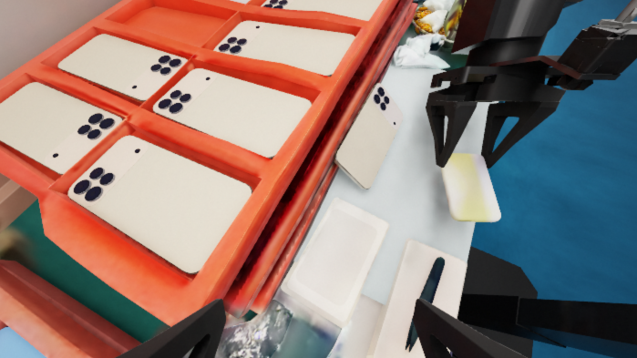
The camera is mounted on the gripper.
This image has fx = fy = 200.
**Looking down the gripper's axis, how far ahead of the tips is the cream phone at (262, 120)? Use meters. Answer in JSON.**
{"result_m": 0.131}

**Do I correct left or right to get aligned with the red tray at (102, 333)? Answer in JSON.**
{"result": "left"}

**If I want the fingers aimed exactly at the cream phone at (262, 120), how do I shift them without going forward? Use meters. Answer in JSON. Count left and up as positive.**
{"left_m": 0.053, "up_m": 0.096}

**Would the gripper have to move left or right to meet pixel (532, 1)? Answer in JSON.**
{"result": "right"}

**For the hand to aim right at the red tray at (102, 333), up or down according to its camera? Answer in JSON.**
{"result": "down"}

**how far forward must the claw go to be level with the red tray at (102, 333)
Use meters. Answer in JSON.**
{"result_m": 0.089}

